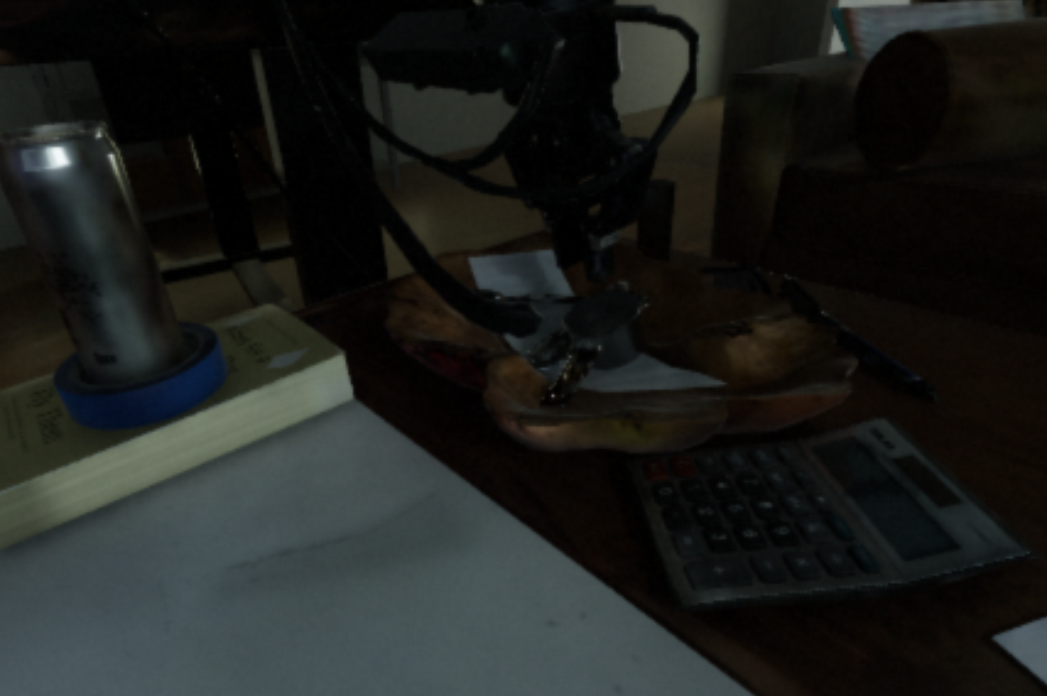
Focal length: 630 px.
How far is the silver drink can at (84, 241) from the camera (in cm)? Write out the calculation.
Physical span ≈ 14.3 cm
Edge pixels: (43, 125), (134, 381)
Apparent span = sqrt((134 - 43)^2 + (381 - 125)^2) = 272 px
Depth = focal length * physical span / apparent span = 630 * 14.3 / 272 = 33.1 cm
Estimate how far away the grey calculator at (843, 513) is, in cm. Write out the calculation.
Physical span ≈ 14.2 cm
Edge pixels: (652, 545), (973, 492)
Apparent span = sqrt((973 - 652)^2 + (545 - 492)^2) = 325 px
Depth = focal length * physical span / apparent span = 630 * 14.2 / 325 = 27.5 cm
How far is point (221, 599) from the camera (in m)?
0.291
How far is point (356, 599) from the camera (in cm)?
28.5
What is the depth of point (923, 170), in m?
0.893
